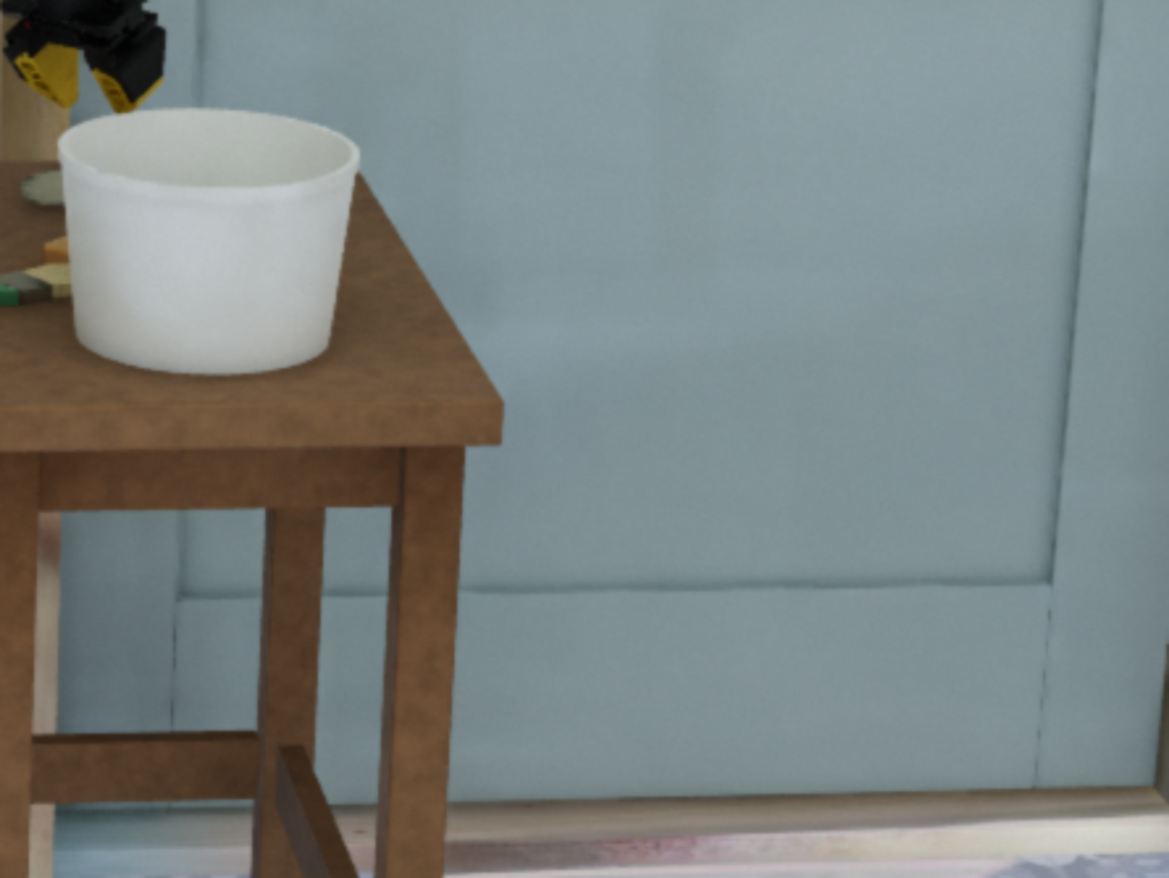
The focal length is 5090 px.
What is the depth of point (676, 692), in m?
4.384
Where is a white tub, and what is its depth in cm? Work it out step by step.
Position in the image: (161, 282)
Opposite edges: (68, 240), (343, 240)
Apparent size = 343 − 68 = 275 px
Real size ≈ 18.1 cm
Depth = focal length × real size ÷ apparent size = 5090 × 18.1 ÷ 275 = 335.0 cm
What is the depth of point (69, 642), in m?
4.295
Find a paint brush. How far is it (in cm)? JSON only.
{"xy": [3, 293], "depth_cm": 345.8}
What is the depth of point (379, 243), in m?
3.638
